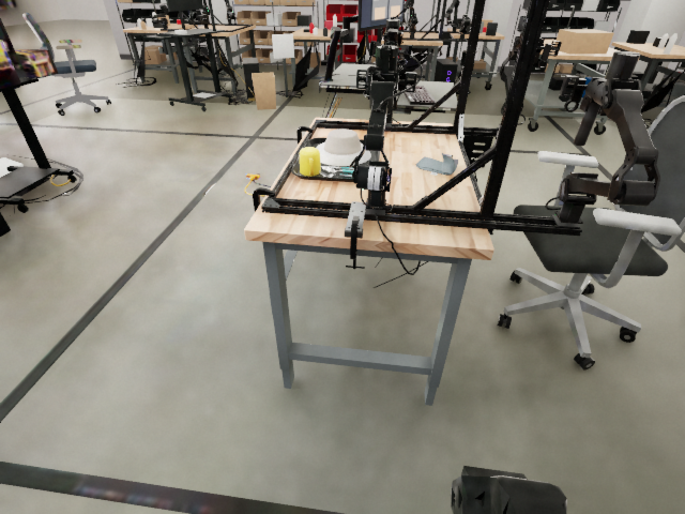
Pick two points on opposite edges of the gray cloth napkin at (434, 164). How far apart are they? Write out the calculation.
Actual span ≈ 17.5 cm
Edge pixels: (415, 164), (457, 164)
Apparent span = 457 - 415 = 42 px
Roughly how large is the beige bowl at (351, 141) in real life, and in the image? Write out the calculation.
Actual span ≈ 14.6 cm
Edge pixels: (325, 141), (359, 141)
Apparent span = 359 - 325 = 34 px
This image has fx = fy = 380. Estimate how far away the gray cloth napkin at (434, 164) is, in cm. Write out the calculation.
Depth = focal length · actual span / apparent span = 380 · 17.5 / 42 = 158.3 cm
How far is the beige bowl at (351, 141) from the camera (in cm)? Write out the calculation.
Depth = focal length · actual span / apparent span = 380 · 14.6 / 34 = 163.2 cm
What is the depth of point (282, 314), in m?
1.412
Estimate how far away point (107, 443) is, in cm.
148.8
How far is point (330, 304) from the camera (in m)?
2.134
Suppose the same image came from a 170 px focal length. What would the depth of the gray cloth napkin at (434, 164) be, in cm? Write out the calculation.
Depth = focal length · actual span / apparent span = 170 · 17.5 / 42 = 70.8 cm
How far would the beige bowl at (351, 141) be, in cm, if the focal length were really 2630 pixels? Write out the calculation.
Depth = focal length · actual span / apparent span = 2630 · 14.6 / 34 = 1129.4 cm
